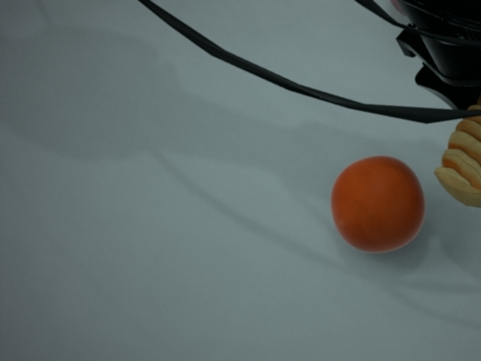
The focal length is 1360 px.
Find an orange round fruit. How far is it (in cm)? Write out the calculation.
Location: (371, 187)
Edges: (366, 157), (389, 251)
Apparent span = √((389 − 366)² + (251 − 157)²) = 97 px
Physical span ≈ 7.5 cm
Distance from the camera = focal length × physical span ÷ apparent span = 1360 × 7.5 ÷ 97 = 105.2 cm
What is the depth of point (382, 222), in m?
1.04
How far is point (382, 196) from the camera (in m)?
1.04
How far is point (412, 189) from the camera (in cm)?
104.7
